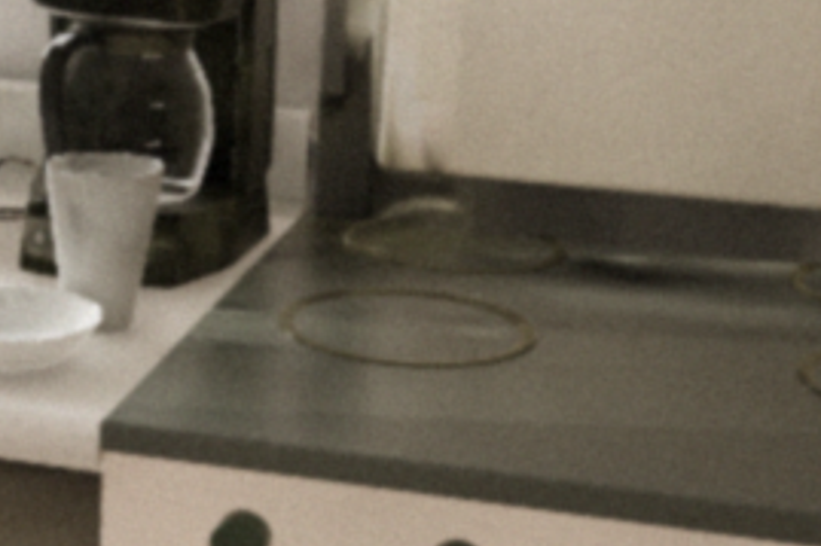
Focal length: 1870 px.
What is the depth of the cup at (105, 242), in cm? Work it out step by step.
Real size ≈ 14.4 cm
Edges: (105, 152), (105, 334)
Size in pixels = 334 − 152 = 182 px
Distance from the camera = focal length × real size ÷ size in pixels = 1870 × 14.4 ÷ 182 = 148.0 cm
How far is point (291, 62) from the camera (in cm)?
179.5
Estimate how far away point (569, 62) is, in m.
1.657
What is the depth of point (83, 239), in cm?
138.9
